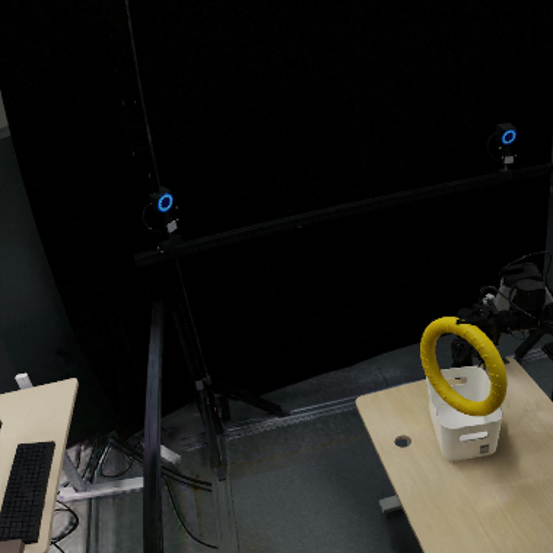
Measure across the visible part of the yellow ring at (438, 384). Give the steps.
Physical span ≈ 27.9 cm
Opposite edges: (430, 322), (496, 409)
Apparent span = sqrt((496 - 430)^2 + (409 - 322)^2) = 109 px
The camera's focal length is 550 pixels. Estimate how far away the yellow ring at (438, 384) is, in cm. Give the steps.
Distance from the camera = focal length * physical span / apparent span = 550 * 27.9 / 109 = 140.8 cm
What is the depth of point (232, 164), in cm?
221.6
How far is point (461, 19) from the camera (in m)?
2.318
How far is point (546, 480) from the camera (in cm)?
142.5
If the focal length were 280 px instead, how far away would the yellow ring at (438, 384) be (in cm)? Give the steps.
Distance from the camera = focal length * physical span / apparent span = 280 * 27.9 / 109 = 71.7 cm
